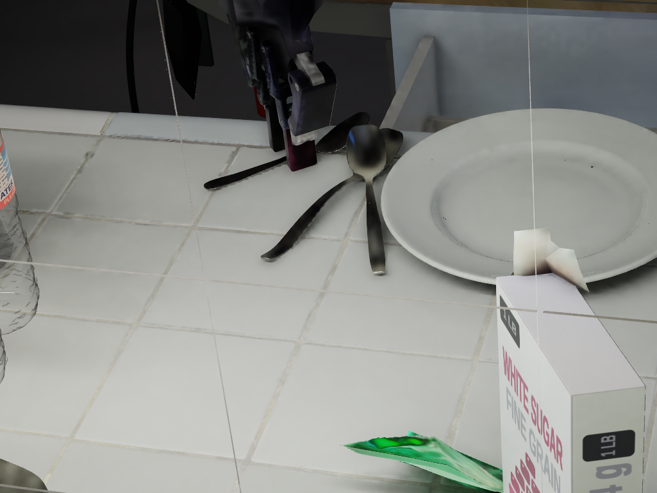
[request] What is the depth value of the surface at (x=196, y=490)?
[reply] 978 millimetres.
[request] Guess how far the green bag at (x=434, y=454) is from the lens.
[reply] 925 millimetres.
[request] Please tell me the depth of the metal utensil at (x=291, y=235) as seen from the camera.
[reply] 1167 millimetres.
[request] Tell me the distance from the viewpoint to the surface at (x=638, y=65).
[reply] 1535 millimetres.
